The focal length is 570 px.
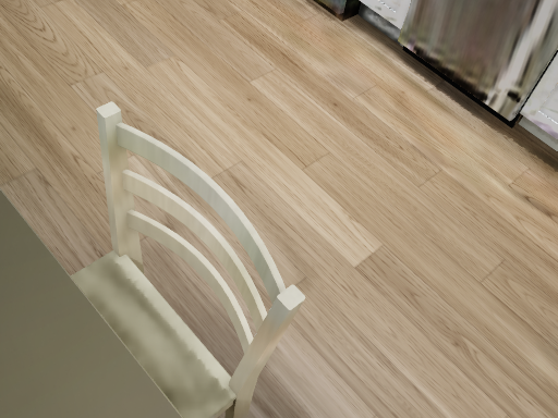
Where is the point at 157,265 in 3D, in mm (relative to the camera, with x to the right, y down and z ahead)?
(-390, 180, 1817)

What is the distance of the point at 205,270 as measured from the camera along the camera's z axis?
100.3cm

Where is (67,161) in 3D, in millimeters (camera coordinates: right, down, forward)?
(-756, -169, 2021)

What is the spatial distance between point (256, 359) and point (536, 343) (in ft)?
4.283

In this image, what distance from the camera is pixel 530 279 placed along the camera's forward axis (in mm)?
1959

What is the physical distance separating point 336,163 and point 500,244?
0.665m

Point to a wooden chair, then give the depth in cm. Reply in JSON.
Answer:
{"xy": [116, 280], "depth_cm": 108.2}

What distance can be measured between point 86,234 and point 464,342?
1262 millimetres

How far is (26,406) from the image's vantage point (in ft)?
2.132

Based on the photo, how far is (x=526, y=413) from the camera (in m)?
1.671

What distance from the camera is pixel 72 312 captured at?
0.724 m

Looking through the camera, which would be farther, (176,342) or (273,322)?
(176,342)

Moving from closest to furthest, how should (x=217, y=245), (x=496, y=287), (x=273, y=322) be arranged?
(x=273, y=322) → (x=217, y=245) → (x=496, y=287)

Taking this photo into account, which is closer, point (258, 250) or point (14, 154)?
point (258, 250)

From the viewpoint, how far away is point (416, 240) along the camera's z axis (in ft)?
6.564

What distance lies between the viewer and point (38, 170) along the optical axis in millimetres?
1983

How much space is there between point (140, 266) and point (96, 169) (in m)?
0.939

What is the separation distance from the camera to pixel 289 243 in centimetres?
192.7
